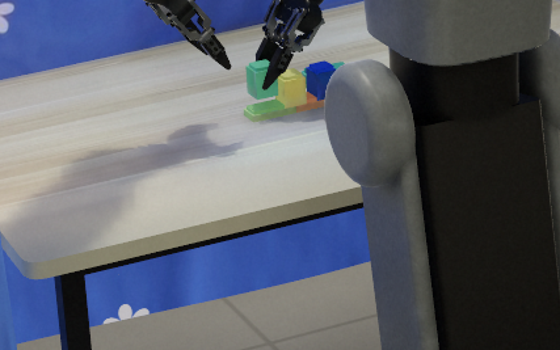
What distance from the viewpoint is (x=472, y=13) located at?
7.586 ft

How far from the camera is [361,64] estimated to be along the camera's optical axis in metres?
2.405

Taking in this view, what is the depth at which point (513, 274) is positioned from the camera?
246.2 cm

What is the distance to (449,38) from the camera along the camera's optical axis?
2.320m

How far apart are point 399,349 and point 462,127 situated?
279 mm

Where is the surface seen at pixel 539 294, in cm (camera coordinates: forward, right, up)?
(248.1, 29.7, -13.7)

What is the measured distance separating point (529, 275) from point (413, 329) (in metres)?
0.147

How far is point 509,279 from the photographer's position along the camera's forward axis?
96.91 inches

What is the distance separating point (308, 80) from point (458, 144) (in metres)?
0.549

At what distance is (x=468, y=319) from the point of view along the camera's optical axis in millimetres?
2448

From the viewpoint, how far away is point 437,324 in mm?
2456

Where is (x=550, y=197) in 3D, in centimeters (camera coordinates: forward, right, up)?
(247.0, 30.8, -2.5)

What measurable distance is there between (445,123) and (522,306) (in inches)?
9.46

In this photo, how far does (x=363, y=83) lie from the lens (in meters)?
2.379

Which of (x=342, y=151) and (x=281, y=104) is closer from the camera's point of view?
(x=342, y=151)

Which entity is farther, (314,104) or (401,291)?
(314,104)
